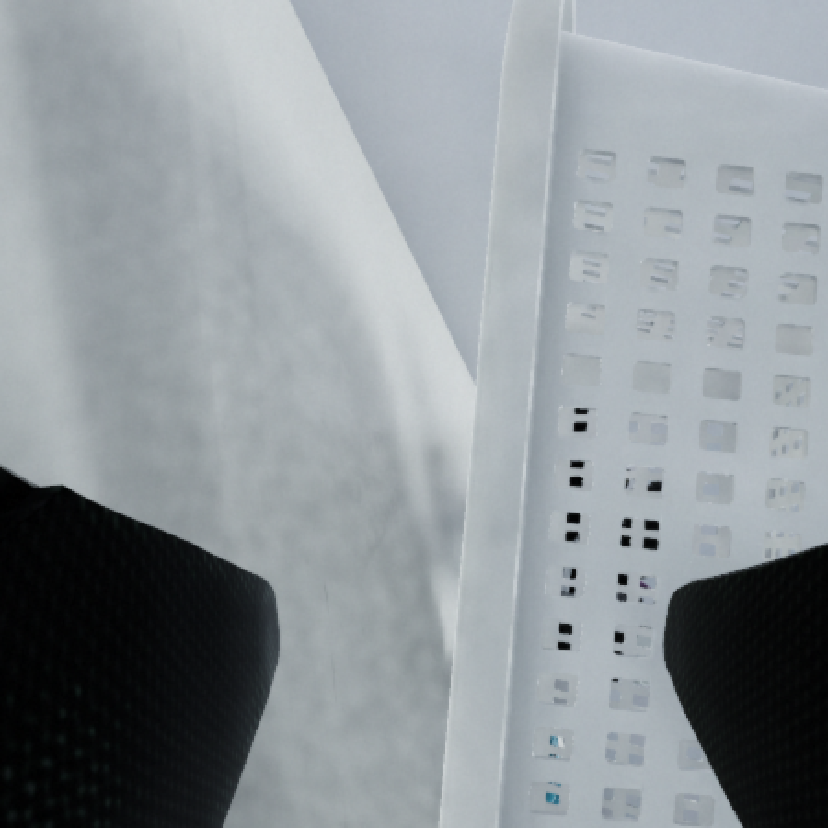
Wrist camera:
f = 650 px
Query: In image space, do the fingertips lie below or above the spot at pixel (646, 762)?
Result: In the image, the fingertips are above the spot at pixel (646, 762).
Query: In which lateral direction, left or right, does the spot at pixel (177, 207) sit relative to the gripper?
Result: To center on the spot at pixel (177, 207), the arm must translate left.
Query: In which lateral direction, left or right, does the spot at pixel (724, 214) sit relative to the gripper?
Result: To center on the spot at pixel (724, 214), the arm must translate right.
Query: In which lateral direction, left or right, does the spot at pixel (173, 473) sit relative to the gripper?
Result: To center on the spot at pixel (173, 473), the arm must translate left.
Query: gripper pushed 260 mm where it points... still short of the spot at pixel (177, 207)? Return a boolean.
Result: False
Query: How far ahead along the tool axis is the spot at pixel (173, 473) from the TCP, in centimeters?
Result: Along the tool axis, the spot at pixel (173, 473) sits beyond the tool tip by 6 cm.
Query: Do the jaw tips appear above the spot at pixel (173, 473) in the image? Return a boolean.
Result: False.
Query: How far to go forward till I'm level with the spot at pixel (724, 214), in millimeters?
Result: To be level with the spot at pixel (724, 214), the gripper must still advance 60 mm.
